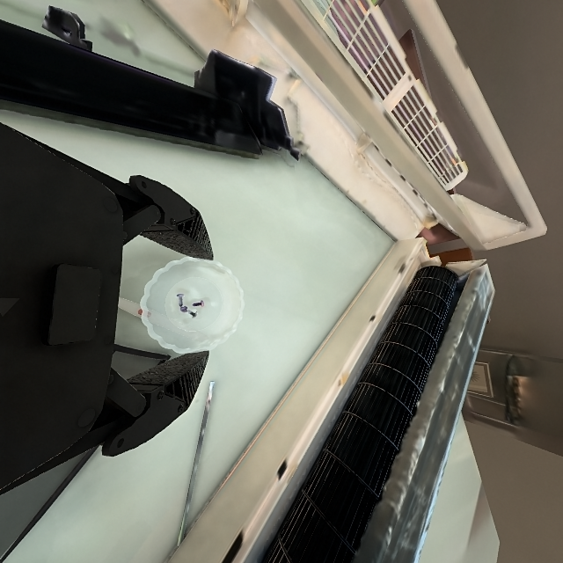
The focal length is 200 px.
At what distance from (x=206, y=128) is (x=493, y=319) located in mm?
1970

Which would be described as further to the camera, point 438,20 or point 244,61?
point 244,61

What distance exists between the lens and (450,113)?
1.130 m

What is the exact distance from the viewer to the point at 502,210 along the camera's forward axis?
3.697 feet

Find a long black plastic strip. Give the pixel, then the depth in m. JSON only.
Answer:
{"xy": [226, 118], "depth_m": 0.269}

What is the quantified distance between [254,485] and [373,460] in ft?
0.489

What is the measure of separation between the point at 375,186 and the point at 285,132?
307 millimetres

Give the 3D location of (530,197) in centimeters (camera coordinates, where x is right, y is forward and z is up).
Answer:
(43.0, 33.7, 14.5)

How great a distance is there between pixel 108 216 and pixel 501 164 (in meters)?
0.484

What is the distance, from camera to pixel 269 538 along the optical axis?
0.232 m

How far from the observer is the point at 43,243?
0.161ft

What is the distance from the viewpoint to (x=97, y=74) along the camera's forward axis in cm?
19.3

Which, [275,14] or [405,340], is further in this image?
[405,340]

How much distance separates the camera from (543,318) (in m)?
1.174

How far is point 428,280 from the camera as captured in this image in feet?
1.473

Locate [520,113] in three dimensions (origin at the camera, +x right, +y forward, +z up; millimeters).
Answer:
(1173, 960, 827)

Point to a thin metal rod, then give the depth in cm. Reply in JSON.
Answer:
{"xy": [201, 428], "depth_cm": 23.8}

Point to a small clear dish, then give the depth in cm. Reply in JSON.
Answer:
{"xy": [208, 276], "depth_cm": 19.8}

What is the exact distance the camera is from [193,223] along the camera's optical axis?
0.139m
